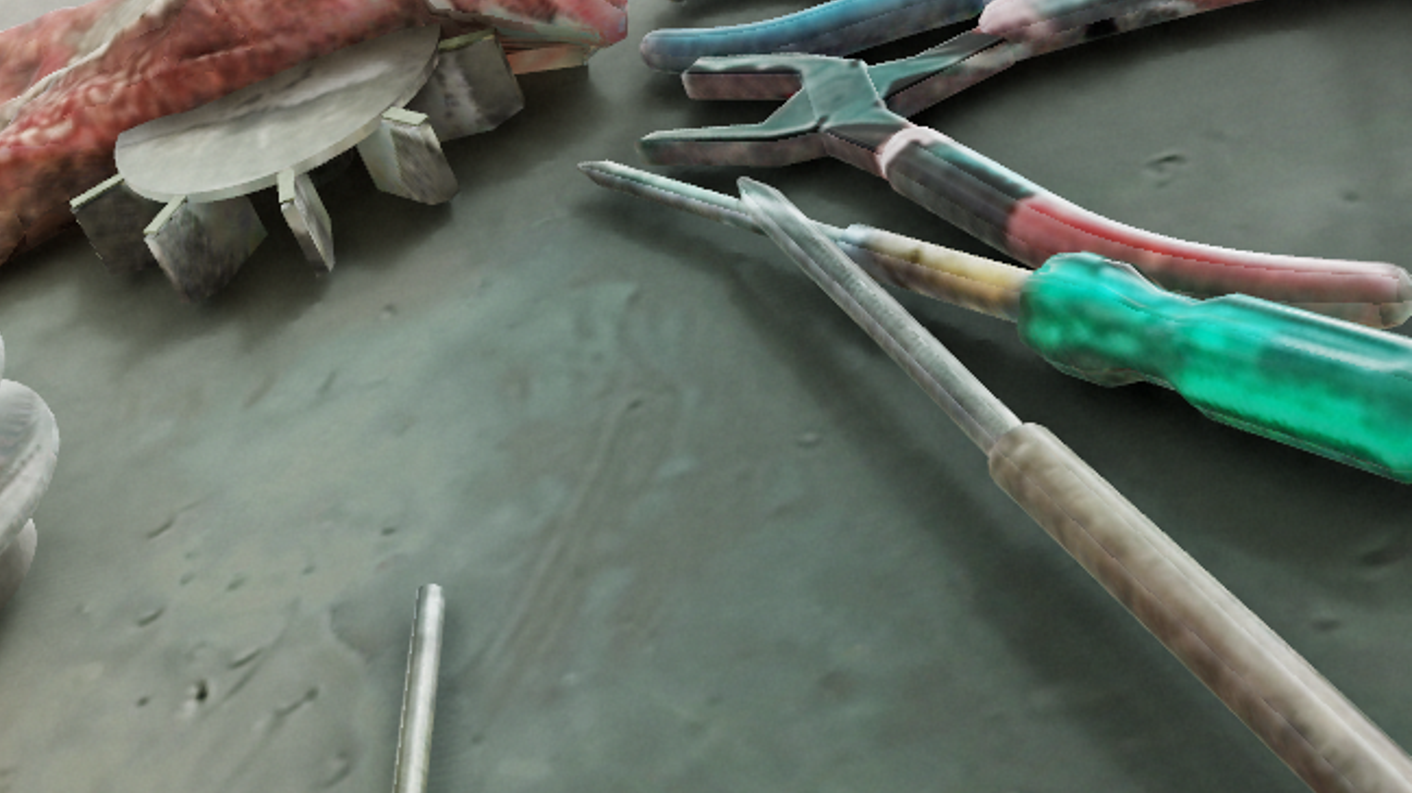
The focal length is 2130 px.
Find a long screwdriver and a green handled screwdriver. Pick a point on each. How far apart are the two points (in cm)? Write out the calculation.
Long screwdriver: at (1047, 478), depth ≈ 34.1 cm
Green handled screwdriver: at (1308, 375), depth ≈ 33.5 cm
Difference in the image plane ≈ 4.3 cm
Depth difference = 34.1 − 33.5 = 0.6 cm
Total distance = √(difference in the image plane² + depth difference²) = √(4.3² + 0.6²) = 4.3 cm
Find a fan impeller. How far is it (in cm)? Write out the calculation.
Location: (164, 199)
Opposite edges: (96, 250), (520, 90)
Span in pixels = √((520 − 96)² + (250 − 90)²) = 453 px
Actual span ≈ 11.5 cm
Distance = focal length × actual span ÷ span in pixels = 2130 × 11.5 ÷ 453 = 54.1 cm
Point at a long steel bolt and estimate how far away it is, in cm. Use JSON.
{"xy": [419, 748], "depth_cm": 36.6}
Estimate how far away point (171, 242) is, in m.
0.51
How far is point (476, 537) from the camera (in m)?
0.41
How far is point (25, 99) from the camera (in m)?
0.59
